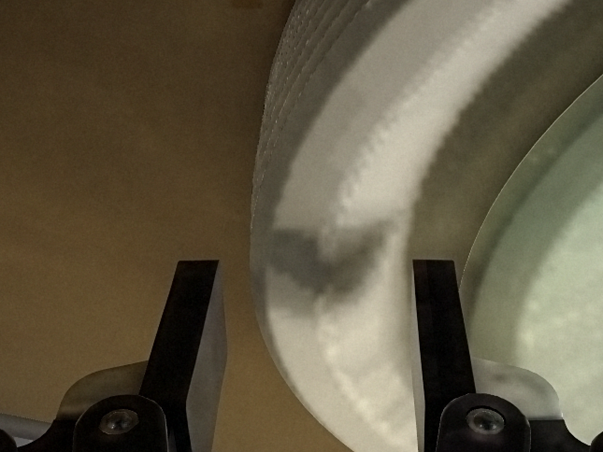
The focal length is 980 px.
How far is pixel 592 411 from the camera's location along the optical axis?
209 millimetres

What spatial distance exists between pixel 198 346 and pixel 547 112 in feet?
0.223

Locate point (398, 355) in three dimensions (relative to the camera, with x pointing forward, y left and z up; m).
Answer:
(0.202, -0.020, -0.027)

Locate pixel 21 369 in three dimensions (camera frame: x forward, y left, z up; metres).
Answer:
(0.283, 0.080, -0.041)

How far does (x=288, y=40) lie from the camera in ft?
0.517

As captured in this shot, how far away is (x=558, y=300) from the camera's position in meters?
0.177

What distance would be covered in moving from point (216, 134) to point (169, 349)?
71 millimetres

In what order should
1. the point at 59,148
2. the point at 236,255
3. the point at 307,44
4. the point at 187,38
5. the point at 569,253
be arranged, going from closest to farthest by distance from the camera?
1. the point at 307,44
2. the point at 569,253
3. the point at 187,38
4. the point at 59,148
5. the point at 236,255

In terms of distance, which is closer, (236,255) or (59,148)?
(59,148)

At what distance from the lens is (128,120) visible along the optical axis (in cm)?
20.5

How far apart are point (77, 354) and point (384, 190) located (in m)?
0.144

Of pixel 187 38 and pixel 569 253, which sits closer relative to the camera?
pixel 569 253

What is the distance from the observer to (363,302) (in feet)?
0.603

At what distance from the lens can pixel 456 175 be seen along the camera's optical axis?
0.171 m

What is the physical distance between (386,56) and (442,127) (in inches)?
1.11

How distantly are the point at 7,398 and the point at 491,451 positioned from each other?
20.7 cm

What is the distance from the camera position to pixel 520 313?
0.175m

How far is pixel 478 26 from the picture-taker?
0.414 feet

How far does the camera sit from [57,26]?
7.36 inches

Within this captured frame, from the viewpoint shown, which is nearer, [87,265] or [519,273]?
[519,273]

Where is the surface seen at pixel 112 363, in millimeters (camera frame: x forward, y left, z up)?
(279, 53, -39)

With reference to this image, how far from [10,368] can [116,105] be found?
11.3 centimetres

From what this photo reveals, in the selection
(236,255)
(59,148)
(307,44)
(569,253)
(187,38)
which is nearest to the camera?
(307,44)
